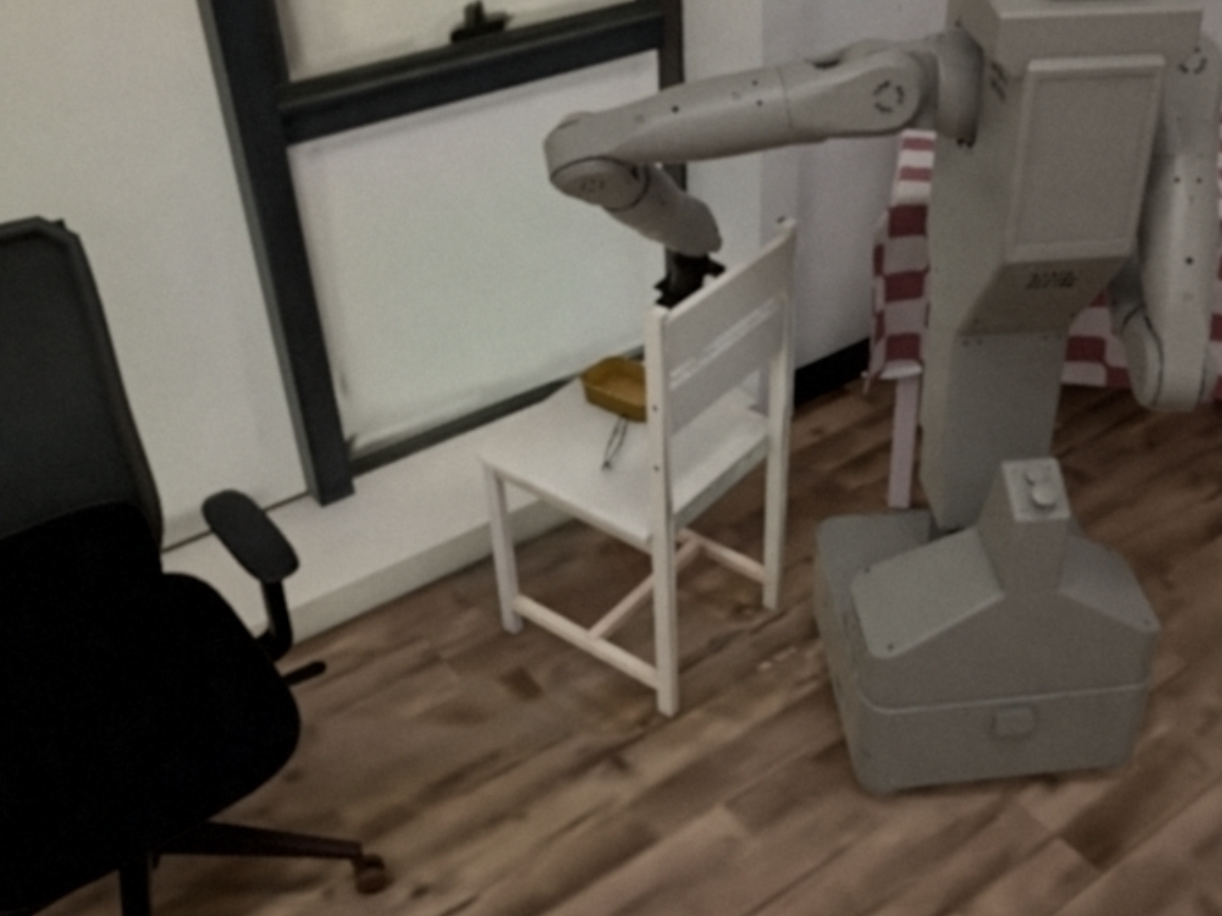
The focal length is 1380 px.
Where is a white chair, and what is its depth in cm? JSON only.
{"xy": [552, 463], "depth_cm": 244.5}
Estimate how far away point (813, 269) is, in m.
3.206
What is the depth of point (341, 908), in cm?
220.0
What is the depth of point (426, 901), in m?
2.211
